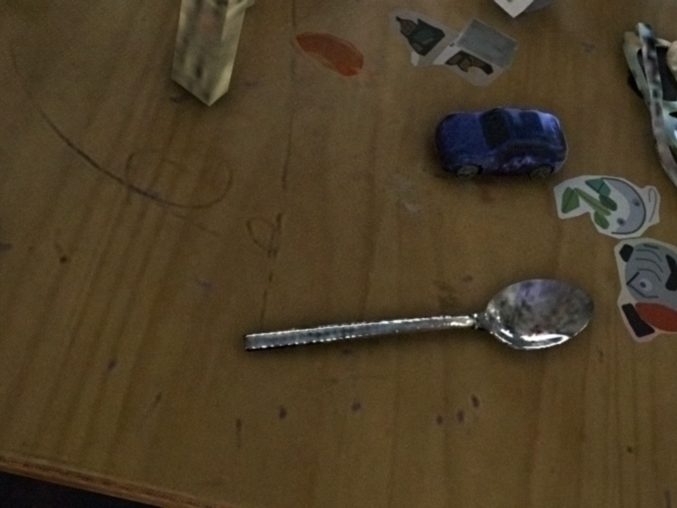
camera to the spot at (646, 125) distance pls Answer: 0.534 m
Guess how far the wooden block located at (215, 34) is from the lens. Answer: 0.428 m
Estimate the camera's range to the spoon located at (537, 327). Answer: 0.443 m
Depth of the spot at (400, 268) from the viewer? Answer: 0.447 m
Distance of the spot at (351, 218) from the lens? Answer: 0.455 m
